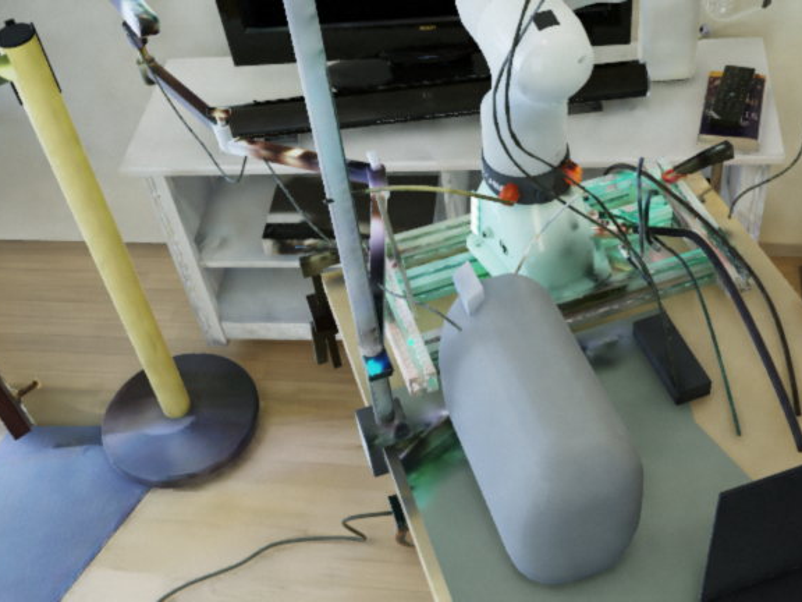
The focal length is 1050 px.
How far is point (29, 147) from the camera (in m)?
2.61
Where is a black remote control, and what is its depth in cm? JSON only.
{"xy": [737, 98], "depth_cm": 186.7}
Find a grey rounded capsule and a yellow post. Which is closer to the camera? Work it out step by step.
Grey rounded capsule: at (543, 418), depth ≈ 106.7 cm
Yellow post: at (176, 421), depth ≈ 230.4 cm
Compare the depths: 106.7 < 230.4
Answer: grey rounded capsule
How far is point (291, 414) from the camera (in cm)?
236.3
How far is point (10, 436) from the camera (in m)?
2.40
